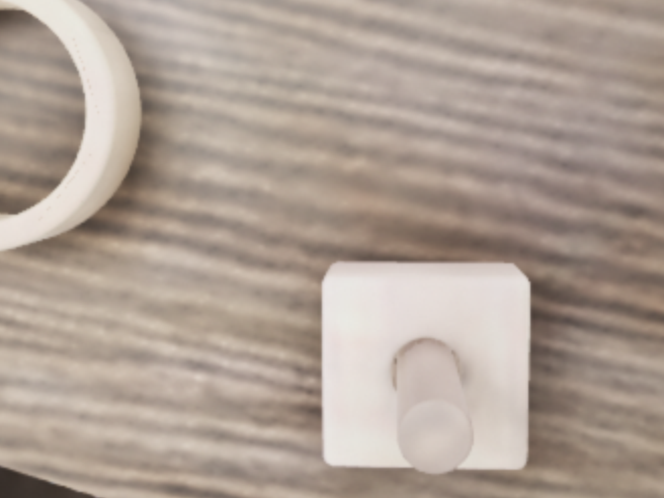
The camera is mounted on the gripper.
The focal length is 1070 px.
Measured point to point, the point at (262, 260) and the thin peg seen at (426, 373) are 4.5 cm apart.
Measured point to point, the point at (561, 169) and the point at (367, 320) are 4.0 cm apart.
Measured point to point, the point at (177, 286) and the point at (375, 326) are 3.6 cm apart.
Measured point to point, the point at (229, 337) and the point at (320, 41) are 4.9 cm apart.
The thin peg seen at (426, 373) has a depth from the camera of 13.3 cm.
From the look of it, the point at (177, 286) is 17.1 cm from the camera.
In camera coordinates, the point at (375, 326) has a depth of 15.3 cm.
The point at (367, 320) lies at roughly 15.3 cm from the camera.
